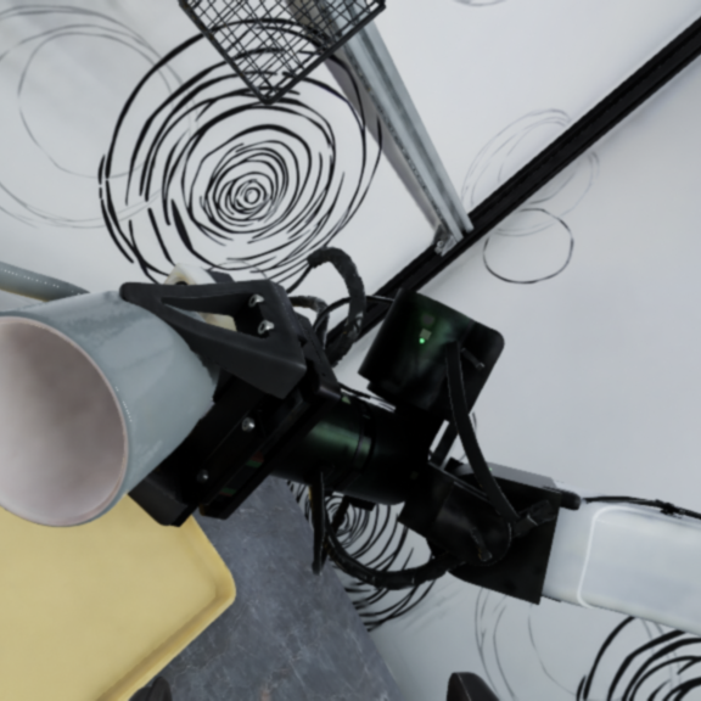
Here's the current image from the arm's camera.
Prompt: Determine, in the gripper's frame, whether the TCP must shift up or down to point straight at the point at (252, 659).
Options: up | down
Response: down

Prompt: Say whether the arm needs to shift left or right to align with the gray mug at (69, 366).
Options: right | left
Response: left

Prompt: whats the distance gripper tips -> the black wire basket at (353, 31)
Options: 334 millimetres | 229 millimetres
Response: 334 millimetres

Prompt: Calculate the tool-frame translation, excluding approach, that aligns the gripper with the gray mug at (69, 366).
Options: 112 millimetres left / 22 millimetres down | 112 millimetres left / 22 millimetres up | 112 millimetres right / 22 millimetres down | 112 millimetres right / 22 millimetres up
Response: 112 millimetres left / 22 millimetres down

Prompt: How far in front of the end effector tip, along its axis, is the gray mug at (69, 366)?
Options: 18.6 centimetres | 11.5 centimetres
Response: 18.6 centimetres

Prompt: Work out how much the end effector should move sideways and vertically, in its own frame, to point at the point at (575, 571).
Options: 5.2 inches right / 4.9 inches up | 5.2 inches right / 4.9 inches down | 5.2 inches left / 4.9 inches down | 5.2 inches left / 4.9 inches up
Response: 5.2 inches right / 4.9 inches down

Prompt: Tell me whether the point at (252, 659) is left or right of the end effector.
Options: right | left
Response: left

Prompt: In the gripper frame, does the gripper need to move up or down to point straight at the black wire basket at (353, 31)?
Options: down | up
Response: up

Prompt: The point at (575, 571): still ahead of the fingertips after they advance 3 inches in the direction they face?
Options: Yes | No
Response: Yes

